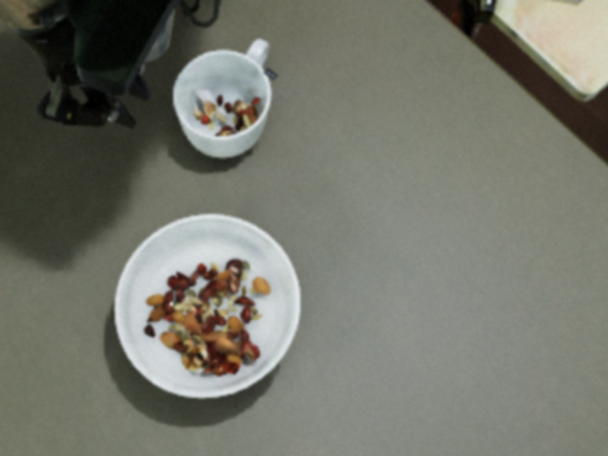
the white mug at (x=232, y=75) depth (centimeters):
101.5
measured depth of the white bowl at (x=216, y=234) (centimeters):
96.0
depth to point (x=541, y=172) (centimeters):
103.8
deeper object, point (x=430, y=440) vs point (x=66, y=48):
point (x=430, y=440)
